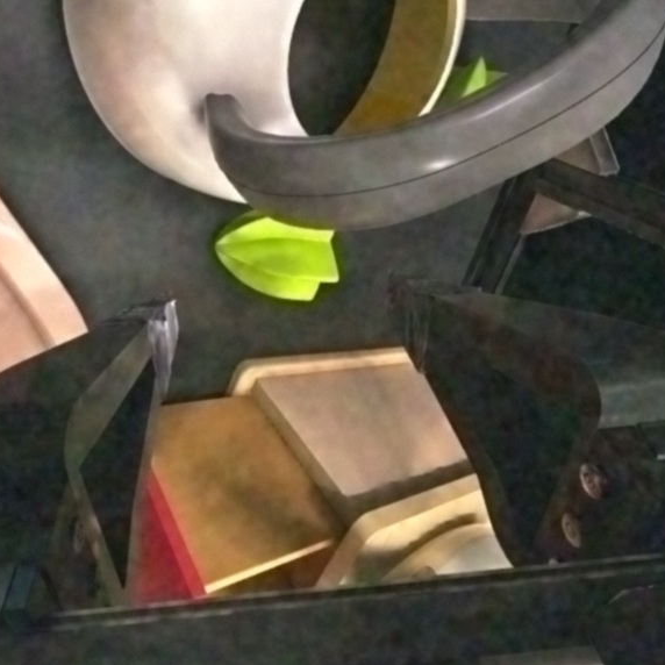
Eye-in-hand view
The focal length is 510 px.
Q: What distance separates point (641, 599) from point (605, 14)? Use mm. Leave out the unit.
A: 89
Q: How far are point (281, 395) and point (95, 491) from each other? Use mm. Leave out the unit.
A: 170
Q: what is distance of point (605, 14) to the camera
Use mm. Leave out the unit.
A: 90
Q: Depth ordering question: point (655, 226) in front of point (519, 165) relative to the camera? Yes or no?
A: no
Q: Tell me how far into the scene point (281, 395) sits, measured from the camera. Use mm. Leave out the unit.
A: 272
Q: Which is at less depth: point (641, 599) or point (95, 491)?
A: point (641, 599)
